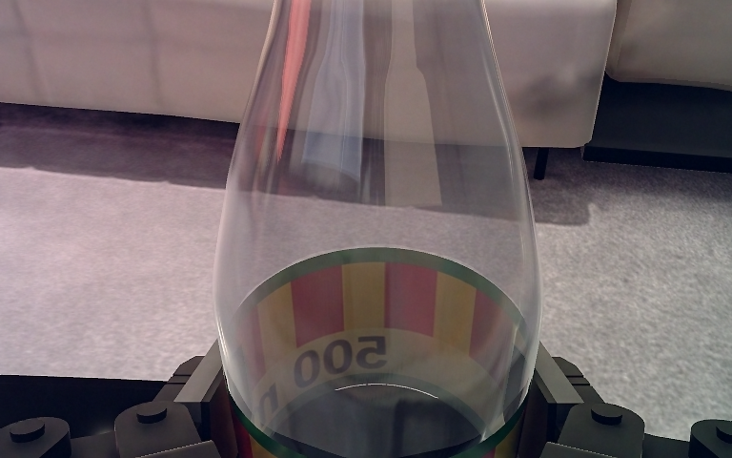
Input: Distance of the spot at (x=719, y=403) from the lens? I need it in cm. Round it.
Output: 76
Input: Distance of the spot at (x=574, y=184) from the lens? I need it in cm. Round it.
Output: 120
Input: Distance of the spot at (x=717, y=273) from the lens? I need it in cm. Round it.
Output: 97
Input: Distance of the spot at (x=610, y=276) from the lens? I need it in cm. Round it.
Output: 97
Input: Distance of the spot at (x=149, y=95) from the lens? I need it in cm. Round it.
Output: 123
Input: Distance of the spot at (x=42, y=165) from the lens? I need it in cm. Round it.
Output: 127
